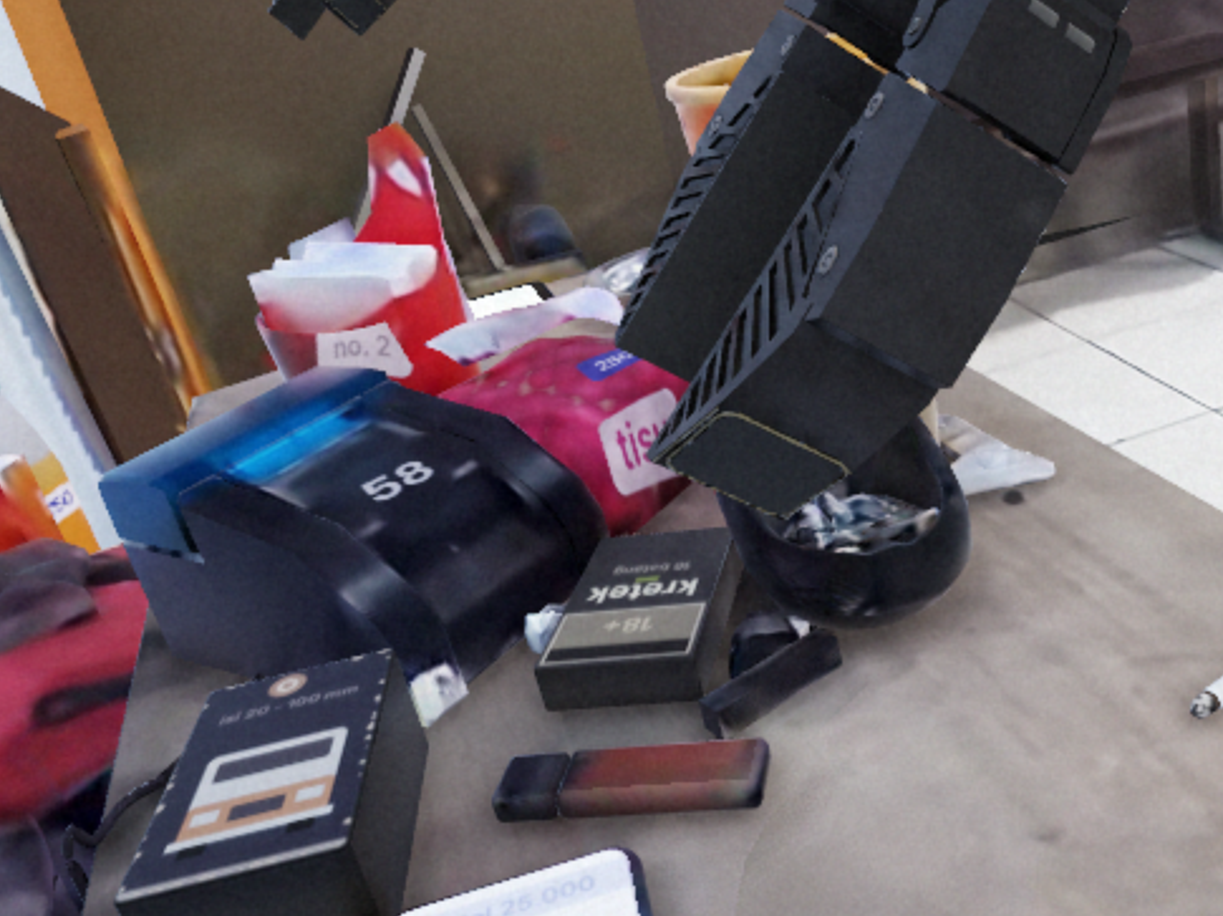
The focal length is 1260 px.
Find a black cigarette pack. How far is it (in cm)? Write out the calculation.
Position in the image: (619, 611)
Edges: (557, 624), (728, 612)
Size in the image = sqrt((728 - 557)^2 + (624 - 612)^2) = 171 px
Real size: about 6.0 cm
Depth = focal length * real size / size in the image = 1260 * 6.0 / 171 = 44.2 cm
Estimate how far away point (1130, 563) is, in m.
0.437
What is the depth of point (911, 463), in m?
0.472
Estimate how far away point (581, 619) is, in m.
0.437
